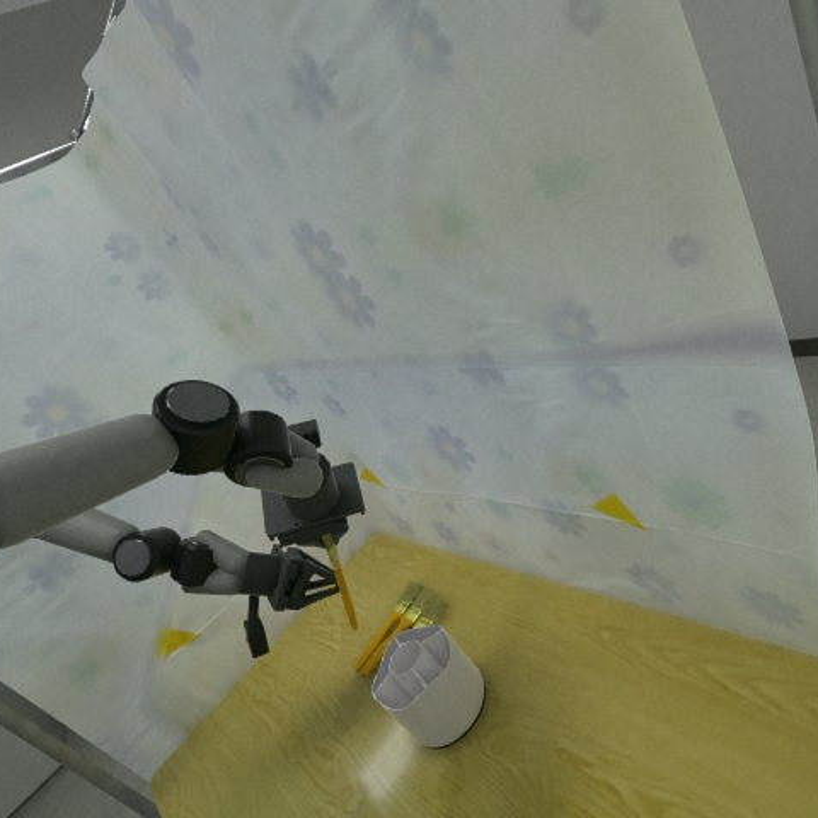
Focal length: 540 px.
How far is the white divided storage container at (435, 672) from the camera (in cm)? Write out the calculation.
Real size ≈ 16.1 cm
Opposite edges: (388, 643), (472, 727)
Size in pixels = √((472 - 388)² + (727 - 643)²) = 119 px
Depth = focal length · real size / size in pixels = 540 · 16.1 / 119 = 73.1 cm
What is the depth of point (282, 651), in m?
1.083
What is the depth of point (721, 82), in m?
1.766
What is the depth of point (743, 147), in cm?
184.8
